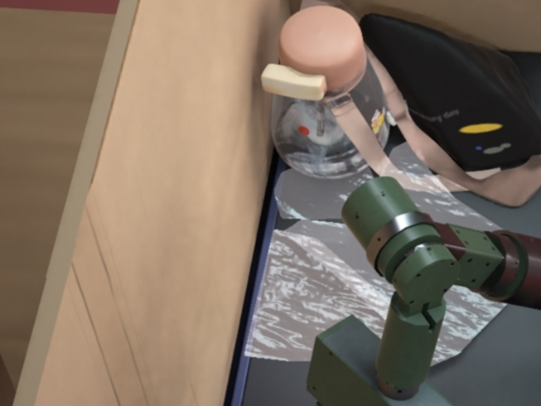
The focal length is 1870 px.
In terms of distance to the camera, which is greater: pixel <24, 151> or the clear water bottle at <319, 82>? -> Pixel <24, 151>
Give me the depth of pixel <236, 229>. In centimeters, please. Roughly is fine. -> Roughly 185cm
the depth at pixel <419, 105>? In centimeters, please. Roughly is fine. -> Roughly 197cm
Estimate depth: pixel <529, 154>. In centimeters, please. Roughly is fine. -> Roughly 196cm
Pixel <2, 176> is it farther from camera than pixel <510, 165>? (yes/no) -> Yes
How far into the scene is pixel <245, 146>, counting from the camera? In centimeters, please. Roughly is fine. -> Roughly 186cm
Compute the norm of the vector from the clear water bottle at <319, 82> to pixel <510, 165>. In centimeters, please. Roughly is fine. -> Roughly 25cm
